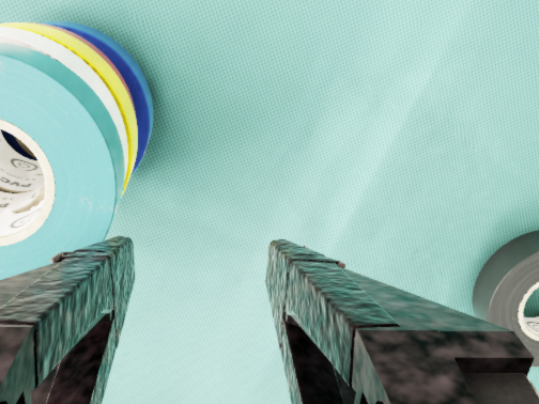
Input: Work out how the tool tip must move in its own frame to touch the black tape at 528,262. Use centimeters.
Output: That's 14.6 cm right, 6.9 cm down and 8.5 cm forward.
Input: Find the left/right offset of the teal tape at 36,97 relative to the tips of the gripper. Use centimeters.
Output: From here, 4.1 cm left.
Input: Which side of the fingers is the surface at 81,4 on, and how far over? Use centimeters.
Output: It comes to 4.9 cm left.
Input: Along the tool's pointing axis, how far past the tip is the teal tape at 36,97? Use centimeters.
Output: 1.5 cm more.
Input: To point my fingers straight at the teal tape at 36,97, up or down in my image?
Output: Looks like up.
